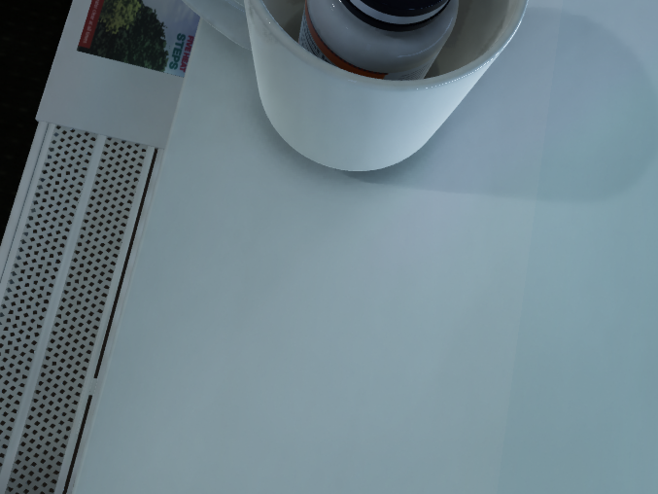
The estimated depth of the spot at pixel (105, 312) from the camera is 0.45 metres.
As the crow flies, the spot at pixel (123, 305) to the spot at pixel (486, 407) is 0.15 metres.
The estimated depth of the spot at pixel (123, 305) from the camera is 0.29 metres.
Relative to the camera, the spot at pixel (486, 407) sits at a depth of 0.30 metres.
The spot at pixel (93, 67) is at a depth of 0.47 metres.
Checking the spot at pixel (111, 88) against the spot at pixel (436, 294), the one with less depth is the spot at pixel (436, 294).
